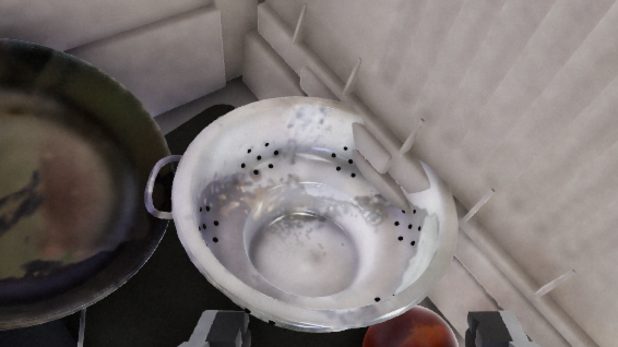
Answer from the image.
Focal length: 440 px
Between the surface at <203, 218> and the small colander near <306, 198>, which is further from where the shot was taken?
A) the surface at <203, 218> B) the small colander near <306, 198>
B
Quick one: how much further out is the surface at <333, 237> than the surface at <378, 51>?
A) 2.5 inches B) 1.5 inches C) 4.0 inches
B
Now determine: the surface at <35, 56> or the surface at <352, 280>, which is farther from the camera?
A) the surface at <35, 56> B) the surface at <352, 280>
B
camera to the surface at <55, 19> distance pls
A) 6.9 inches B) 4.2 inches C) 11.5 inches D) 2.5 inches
A
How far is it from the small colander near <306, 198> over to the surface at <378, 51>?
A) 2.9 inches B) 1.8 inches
A
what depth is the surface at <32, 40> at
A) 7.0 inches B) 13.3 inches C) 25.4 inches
A
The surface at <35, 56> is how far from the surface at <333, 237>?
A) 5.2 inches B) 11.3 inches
A
